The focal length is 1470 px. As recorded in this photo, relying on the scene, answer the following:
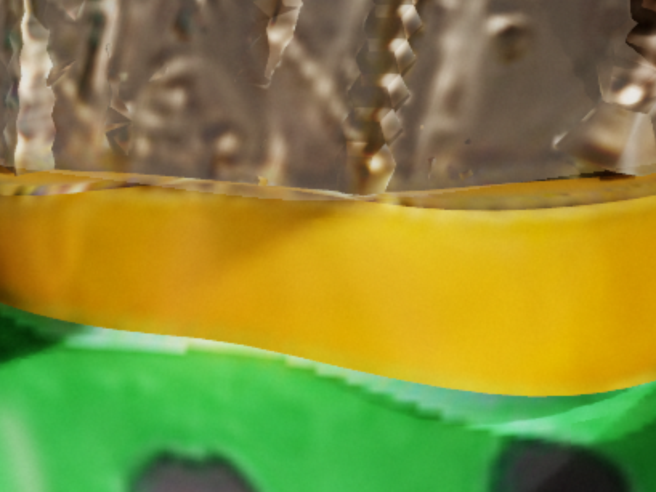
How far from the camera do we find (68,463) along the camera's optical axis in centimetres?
8.3

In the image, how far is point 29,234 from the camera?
8.1cm

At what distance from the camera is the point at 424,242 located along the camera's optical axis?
78mm

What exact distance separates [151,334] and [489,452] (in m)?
0.019

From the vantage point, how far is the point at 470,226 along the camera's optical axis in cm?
7.7

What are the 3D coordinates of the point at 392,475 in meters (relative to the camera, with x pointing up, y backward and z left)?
(-0.012, -0.079, -0.003)

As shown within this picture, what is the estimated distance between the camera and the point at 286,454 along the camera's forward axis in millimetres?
80

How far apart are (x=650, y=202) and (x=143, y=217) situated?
0.091 ft

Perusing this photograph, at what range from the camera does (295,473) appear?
0.080m

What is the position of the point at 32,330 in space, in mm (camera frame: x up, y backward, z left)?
(-5, -82, 16)

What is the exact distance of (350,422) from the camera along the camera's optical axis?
0.079 metres

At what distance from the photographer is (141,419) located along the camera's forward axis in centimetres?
8.1

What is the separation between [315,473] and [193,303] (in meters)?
0.011

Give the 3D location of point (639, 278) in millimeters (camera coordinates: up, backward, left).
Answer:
(-2, -77, -16)

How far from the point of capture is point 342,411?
79 millimetres
